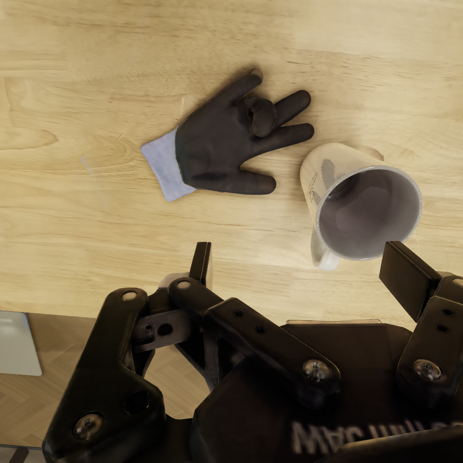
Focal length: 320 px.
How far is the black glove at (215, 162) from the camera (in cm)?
35.4
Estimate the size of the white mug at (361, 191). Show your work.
True size ≈ 10.0 cm
Endpoints: (355, 149), (371, 259)
Size in the image = √((371 − 355)² + (259 − 149)²) = 111 px
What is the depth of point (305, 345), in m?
0.080
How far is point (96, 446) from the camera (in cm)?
6.2
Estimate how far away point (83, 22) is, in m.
0.309
